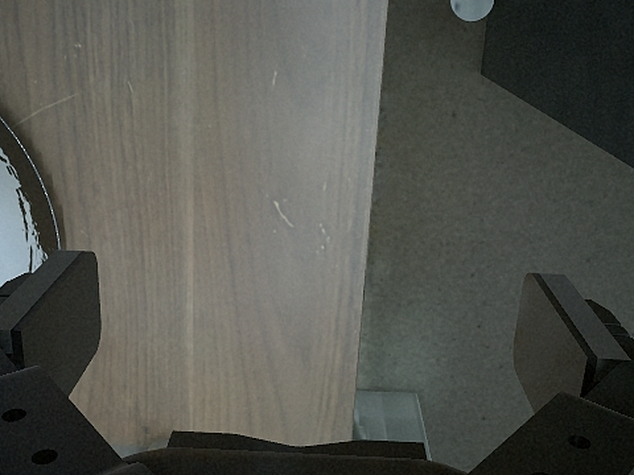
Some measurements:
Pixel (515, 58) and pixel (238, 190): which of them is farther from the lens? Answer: Pixel (515, 58)
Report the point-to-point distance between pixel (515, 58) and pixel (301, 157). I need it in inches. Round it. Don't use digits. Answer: Twenty-seven inches
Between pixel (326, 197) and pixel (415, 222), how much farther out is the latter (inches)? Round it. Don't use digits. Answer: Thirty-six inches
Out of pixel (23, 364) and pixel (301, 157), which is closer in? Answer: Pixel (23, 364)
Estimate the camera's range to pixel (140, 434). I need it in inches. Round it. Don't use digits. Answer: Twenty inches
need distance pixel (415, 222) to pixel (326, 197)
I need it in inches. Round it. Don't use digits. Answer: Thirty-seven inches
